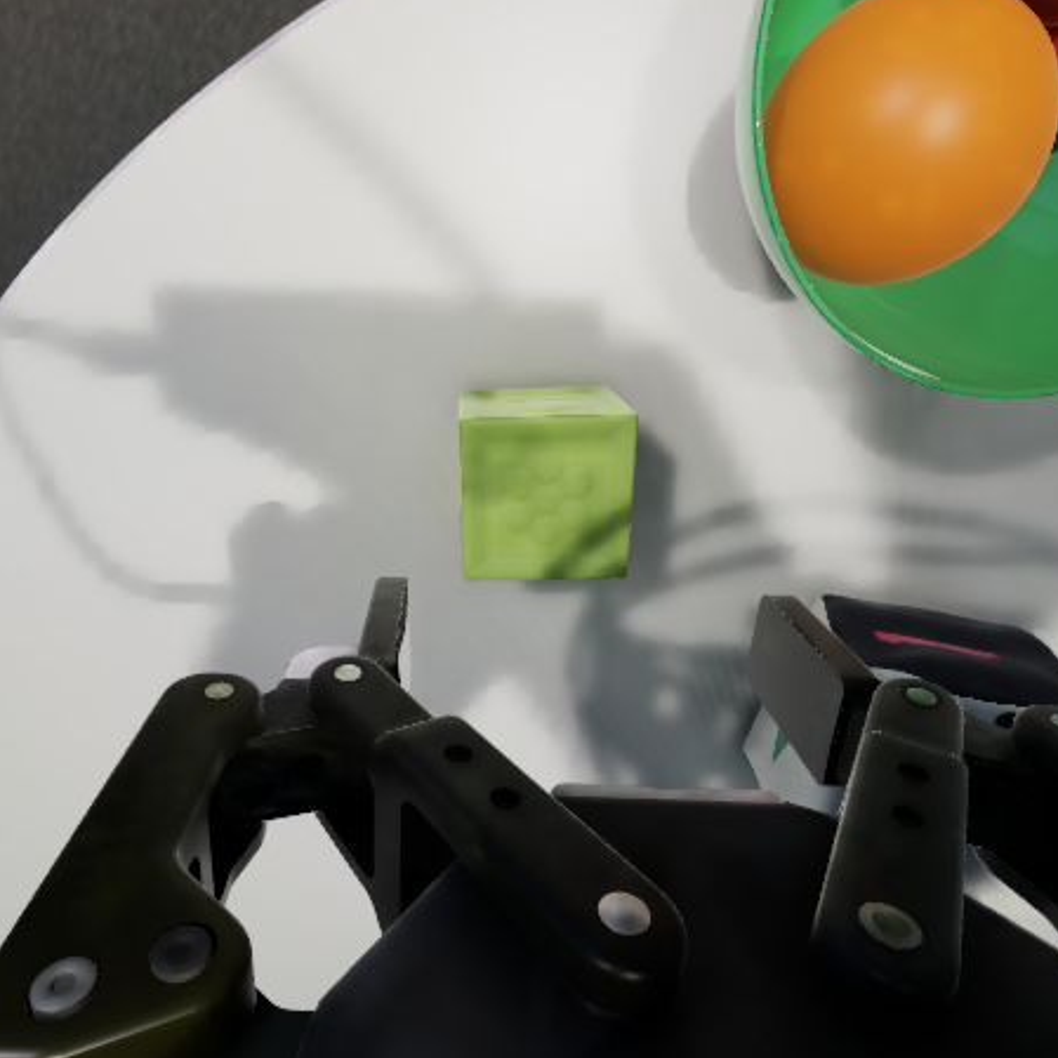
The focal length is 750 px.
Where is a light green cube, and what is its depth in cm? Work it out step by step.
Position in the image: (564, 481)
Endpoints: (459, 483), (633, 483)
Size in the image = 633 - 459 = 174 px
True size ≈ 5.4 cm
Depth = focal length × true size / size in the image = 750 × 5.4 / 174 = 23.3 cm
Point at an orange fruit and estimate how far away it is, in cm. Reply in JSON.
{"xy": [971, 128], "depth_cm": 17.0}
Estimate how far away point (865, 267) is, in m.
0.200
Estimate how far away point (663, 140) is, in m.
0.246
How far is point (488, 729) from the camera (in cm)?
33.0
